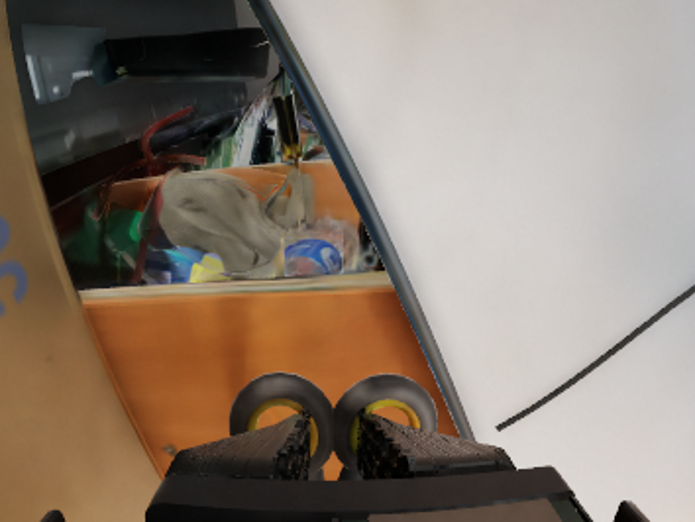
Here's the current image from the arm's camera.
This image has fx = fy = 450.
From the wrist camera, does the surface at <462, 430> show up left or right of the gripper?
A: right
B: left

A

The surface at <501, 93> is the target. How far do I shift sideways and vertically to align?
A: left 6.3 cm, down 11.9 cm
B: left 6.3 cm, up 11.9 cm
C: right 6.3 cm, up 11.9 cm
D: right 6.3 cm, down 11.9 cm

C

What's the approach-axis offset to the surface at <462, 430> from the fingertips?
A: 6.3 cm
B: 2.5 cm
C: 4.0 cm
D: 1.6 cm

A

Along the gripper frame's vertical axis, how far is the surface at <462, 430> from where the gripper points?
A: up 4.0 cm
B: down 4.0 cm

B

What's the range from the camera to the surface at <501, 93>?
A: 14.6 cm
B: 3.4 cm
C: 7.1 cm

A

